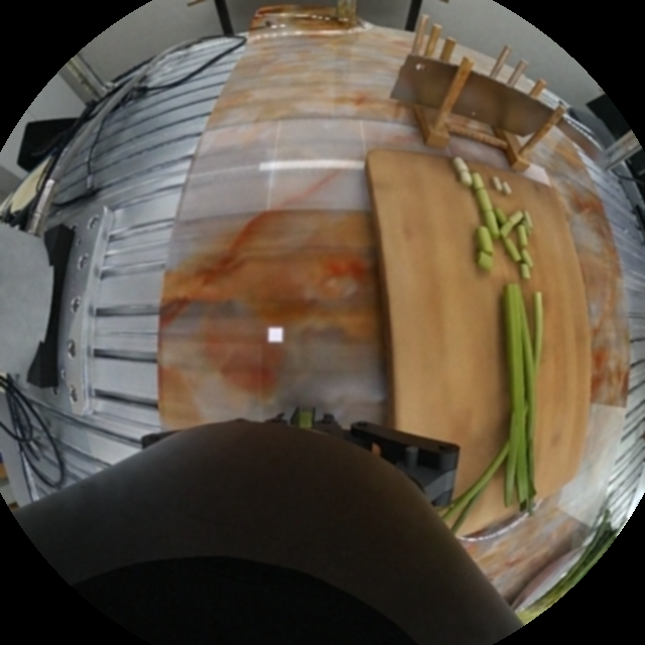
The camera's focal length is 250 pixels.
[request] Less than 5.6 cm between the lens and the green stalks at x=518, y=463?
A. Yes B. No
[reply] B.
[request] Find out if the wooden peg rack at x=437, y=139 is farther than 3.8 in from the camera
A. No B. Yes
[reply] B.
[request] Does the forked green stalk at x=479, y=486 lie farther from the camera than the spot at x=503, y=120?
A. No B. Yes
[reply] A.
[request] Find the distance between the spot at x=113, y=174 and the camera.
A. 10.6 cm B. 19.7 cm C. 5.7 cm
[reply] B.
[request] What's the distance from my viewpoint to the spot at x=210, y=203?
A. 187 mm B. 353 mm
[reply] A.
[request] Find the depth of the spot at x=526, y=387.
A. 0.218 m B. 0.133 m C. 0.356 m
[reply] B.
